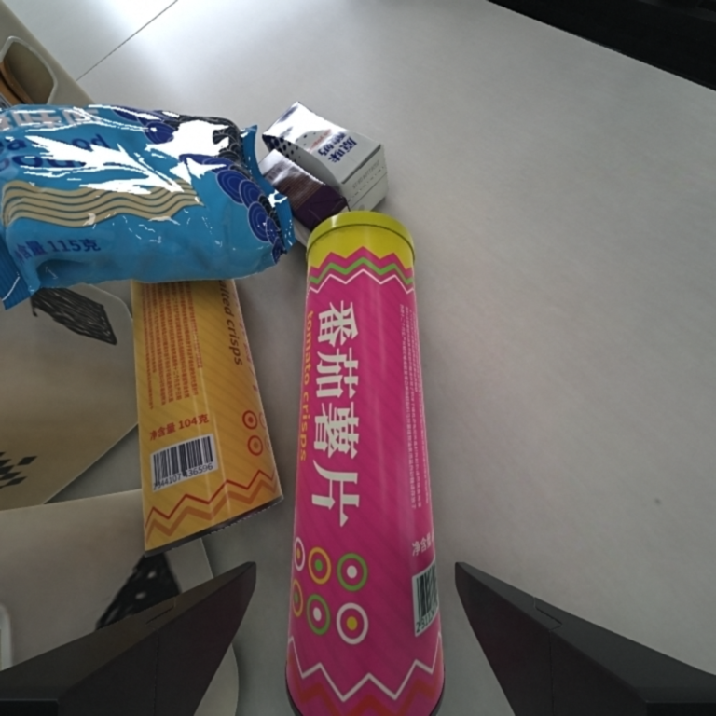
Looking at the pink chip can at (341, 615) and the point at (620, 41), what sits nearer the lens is the pink chip can at (341, 615).
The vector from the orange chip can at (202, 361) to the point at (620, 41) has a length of 47.3 centimetres.
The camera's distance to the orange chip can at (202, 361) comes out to 14.4 centimetres.
